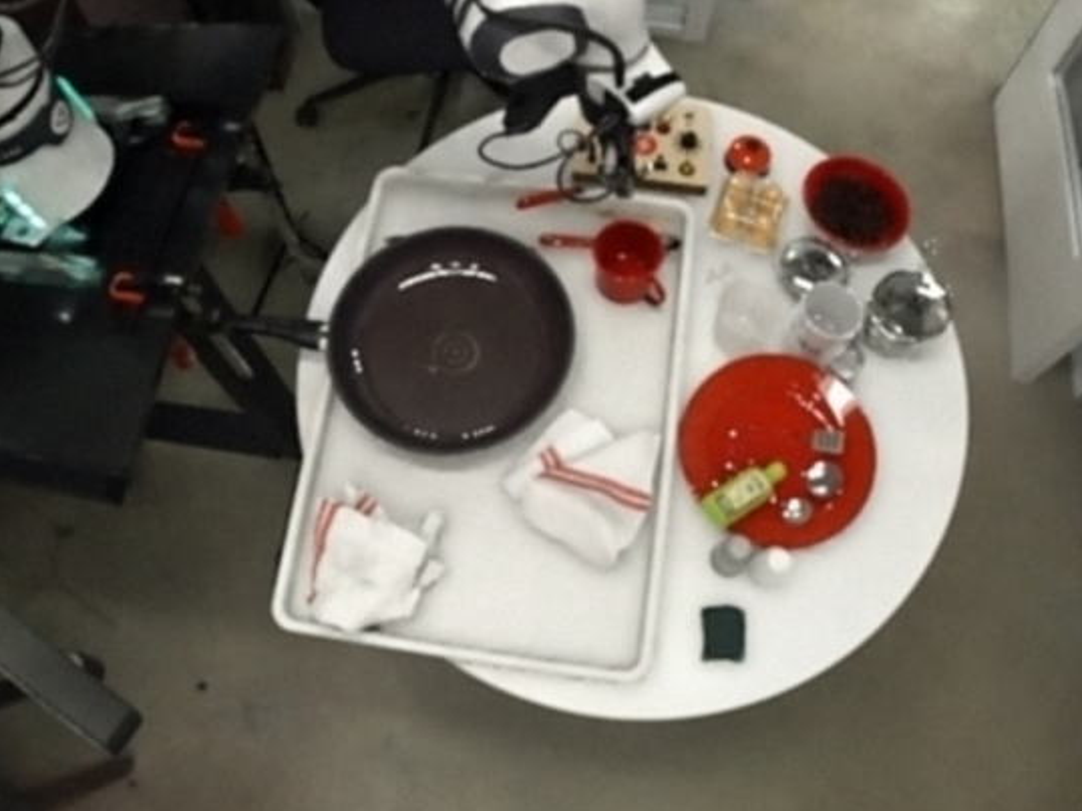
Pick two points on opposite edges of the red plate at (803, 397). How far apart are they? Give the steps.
True span ≈ 25.7 cm
Edges: (706, 378), (850, 523)
Apparent span = √((850 - 706)² + (523 - 378)²) = 204 px
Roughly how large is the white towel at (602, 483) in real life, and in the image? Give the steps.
True span ≈ 16.3 cm
Edges: (537, 439), (645, 513)
Apparent span = √((645 - 537)² + (513 - 439)²) = 131 px
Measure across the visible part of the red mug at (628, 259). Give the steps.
True span ≈ 11.3 cm
Edges: (628, 219), (628, 305)
Apparent span = 305 - 219 = 86 px
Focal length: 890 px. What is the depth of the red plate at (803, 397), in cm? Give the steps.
Distance from the camera = focal length × true span / apparent span = 890 × 25.7 / 204 = 112.1 cm
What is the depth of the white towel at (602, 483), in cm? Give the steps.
Distance from the camera = focal length × true span / apparent span = 890 × 16.3 / 131 = 110.7 cm
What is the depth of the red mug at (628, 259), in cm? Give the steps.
Distance from the camera = focal length × true span / apparent span = 890 × 11.3 / 86 = 116.9 cm
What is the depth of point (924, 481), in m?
1.103
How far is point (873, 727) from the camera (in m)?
1.705
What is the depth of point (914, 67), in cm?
225.6
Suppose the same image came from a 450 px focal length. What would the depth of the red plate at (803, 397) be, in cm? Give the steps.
Distance from the camera = focal length × true span / apparent span = 450 × 25.7 / 204 = 56.7 cm
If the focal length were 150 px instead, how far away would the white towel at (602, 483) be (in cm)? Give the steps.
Distance from the camera = focal length × true span / apparent span = 150 × 16.3 / 131 = 18.7 cm
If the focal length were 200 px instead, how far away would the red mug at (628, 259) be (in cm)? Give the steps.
Distance from the camera = focal length × true span / apparent span = 200 × 11.3 / 86 = 26.3 cm
